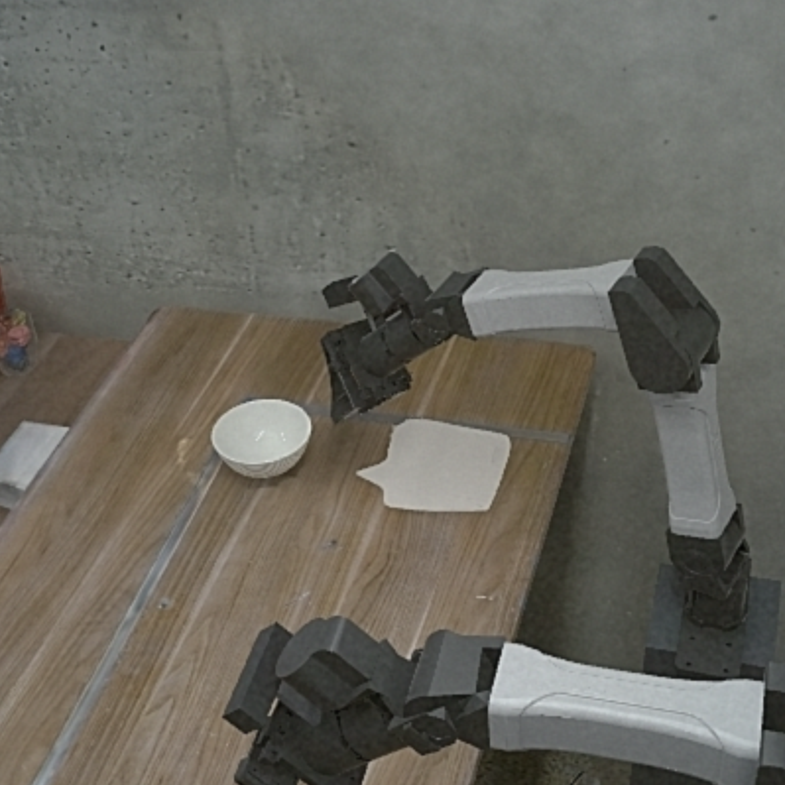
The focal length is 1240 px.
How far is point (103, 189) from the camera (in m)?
2.03
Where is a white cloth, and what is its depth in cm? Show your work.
Location: (443, 467)
Opposite edges: (383, 461), (503, 473)
Size in the image = sqrt((503 - 383)^2 + (473 - 461)^2) = 121 px
Physical size ≈ 16.6 cm
Depth = focal length * physical size / size in the image = 1240 * 16.6 / 121 = 170.1 cm
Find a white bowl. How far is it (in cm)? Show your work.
Location: (256, 429)
Opposite edges: (212, 438), (308, 438)
Size in the image = 308 - 212 = 96 px
Physical size ≈ 13.6 cm
Depth = focal length * physical size / size in the image = 1240 * 13.6 / 96 = 175.7 cm
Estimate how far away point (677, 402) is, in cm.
127.5
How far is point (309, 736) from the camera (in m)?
1.01
